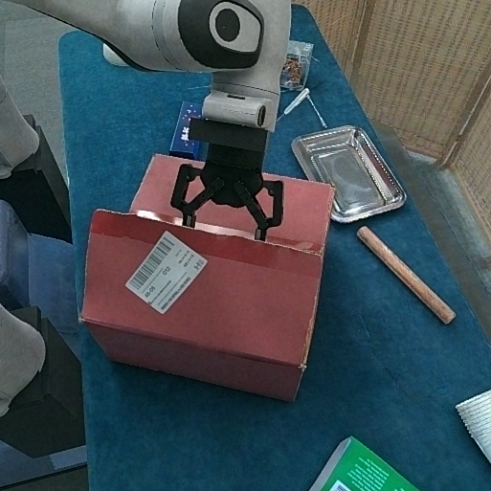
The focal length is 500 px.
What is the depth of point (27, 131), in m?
1.059
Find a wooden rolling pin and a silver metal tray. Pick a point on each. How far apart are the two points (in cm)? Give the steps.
Wooden rolling pin: at (377, 247), depth ~ 98.2 cm
Silver metal tray: at (368, 189), depth ~ 109.1 cm
Offset in the image plane ~ 12.4 cm
Depth offset = 109.1 - 98.2 = 10.9 cm
Distance = sqrt(offset in the image plane**2 + depth offset**2) = sqrt(12.4**2 + 10.9**2) = 16.5 cm
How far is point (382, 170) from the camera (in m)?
1.100
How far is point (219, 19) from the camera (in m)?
0.515
